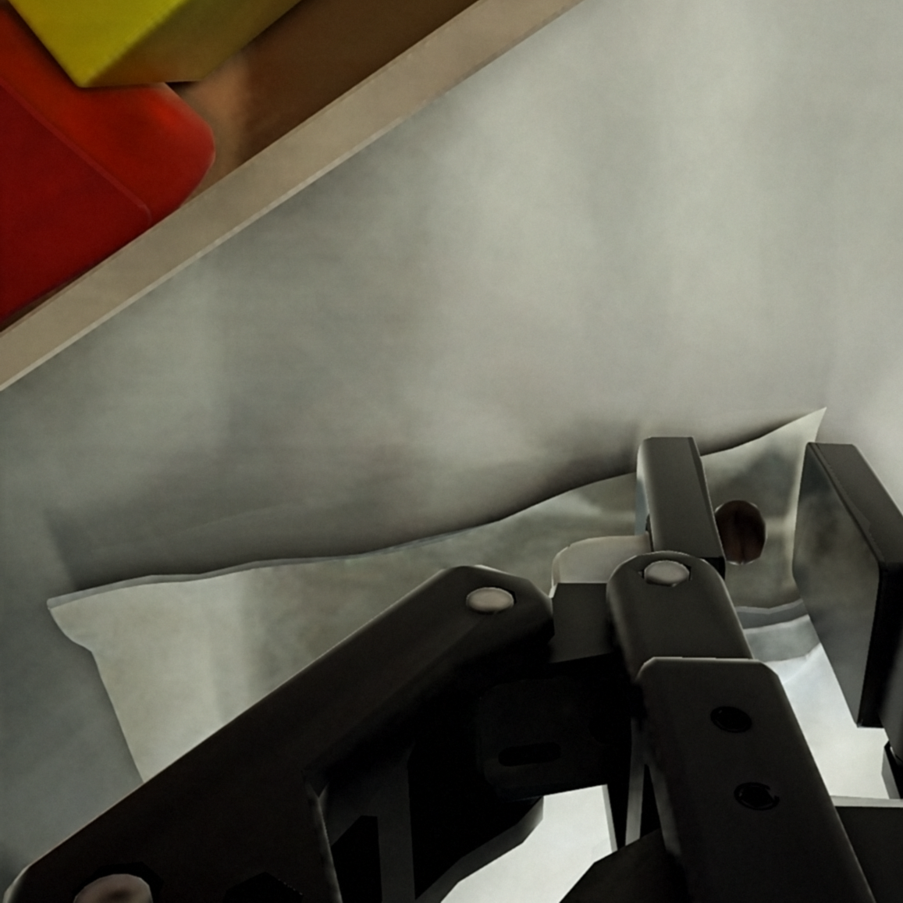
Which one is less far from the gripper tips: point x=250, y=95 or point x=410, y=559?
point x=410, y=559
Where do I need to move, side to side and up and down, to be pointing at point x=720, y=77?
left by 0.6 centimeters, then up by 5.7 centimeters
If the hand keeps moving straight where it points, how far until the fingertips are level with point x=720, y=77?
around 0.9 centimeters
